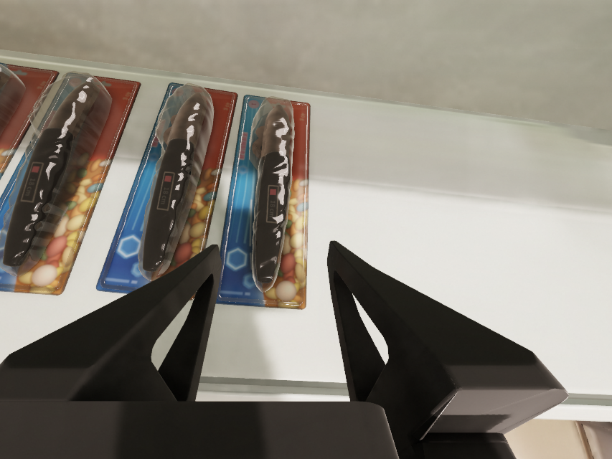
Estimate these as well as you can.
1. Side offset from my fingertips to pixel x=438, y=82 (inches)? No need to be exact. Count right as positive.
7
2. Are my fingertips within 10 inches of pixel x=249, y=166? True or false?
true
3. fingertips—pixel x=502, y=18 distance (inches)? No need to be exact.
11
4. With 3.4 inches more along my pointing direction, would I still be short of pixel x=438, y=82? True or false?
true
